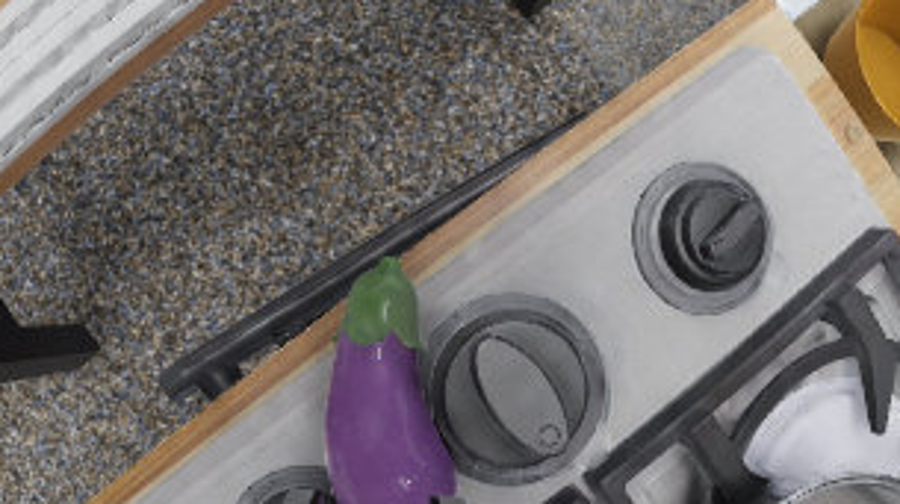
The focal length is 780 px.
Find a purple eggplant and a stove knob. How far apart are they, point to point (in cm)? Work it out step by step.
Purple eggplant: at (376, 493), depth ≈ 20.2 cm
Stove knob: at (538, 396), depth ≈ 21.4 cm
Offset across the image ≈ 5.1 cm
Depth offset = 21.4 - 20.2 = 1.2 cm
Straight-line distance = √(offset across the image² + depth offset²) = √(5.1² + 1.2²) = 5.2 cm
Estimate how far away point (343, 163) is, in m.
0.770
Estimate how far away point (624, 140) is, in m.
0.239
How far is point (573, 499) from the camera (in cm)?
22.9
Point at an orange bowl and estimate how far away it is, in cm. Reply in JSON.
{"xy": [889, 36], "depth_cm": 33.5}
